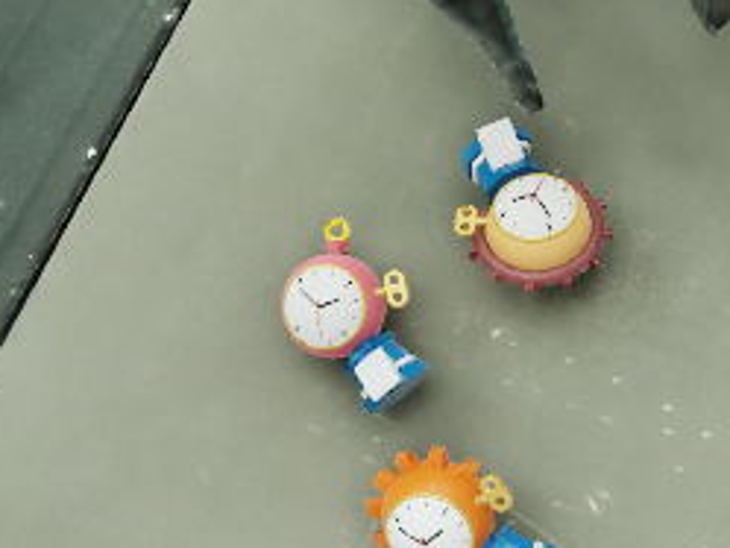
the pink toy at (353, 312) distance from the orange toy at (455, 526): 67 mm
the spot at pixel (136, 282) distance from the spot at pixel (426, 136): 99 mm
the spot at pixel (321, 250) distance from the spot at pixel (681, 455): 120 mm
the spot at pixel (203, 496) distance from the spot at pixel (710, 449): 142 mm
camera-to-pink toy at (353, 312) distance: 435 mm
